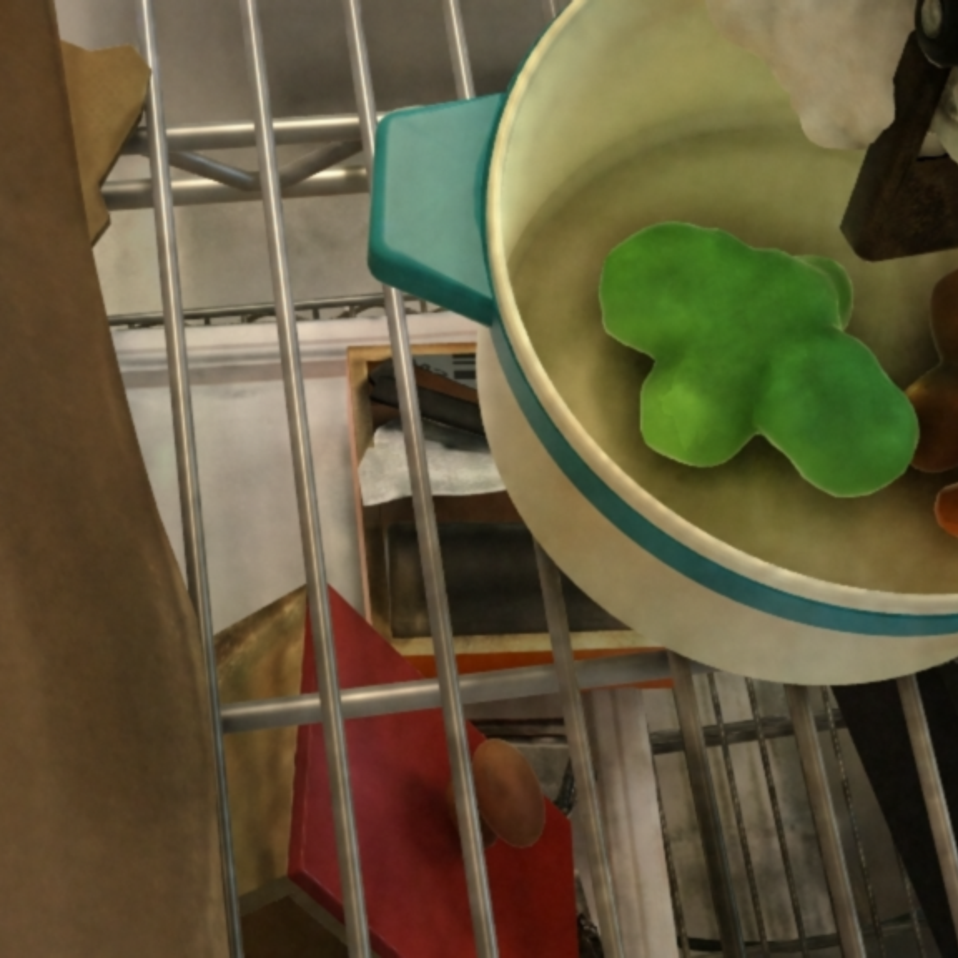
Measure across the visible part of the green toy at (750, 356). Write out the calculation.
True size ≈ 5.2 cm
Opposite edges: (604, 325), (901, 389)
Size in pixels = √((901 - 604)² + (389 - 325)²) = 304 px
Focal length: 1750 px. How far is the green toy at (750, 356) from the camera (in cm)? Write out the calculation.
Depth = focal length × true size / size in pixels = 1750 × 5.2 / 304 = 29.9 cm
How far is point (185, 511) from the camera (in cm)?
30.0
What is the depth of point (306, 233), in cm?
113.5
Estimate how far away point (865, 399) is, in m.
0.288
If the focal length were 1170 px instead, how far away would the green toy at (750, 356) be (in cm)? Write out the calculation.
Depth = focal length × true size / size in pixels = 1170 × 5.2 / 304 = 20.0 cm
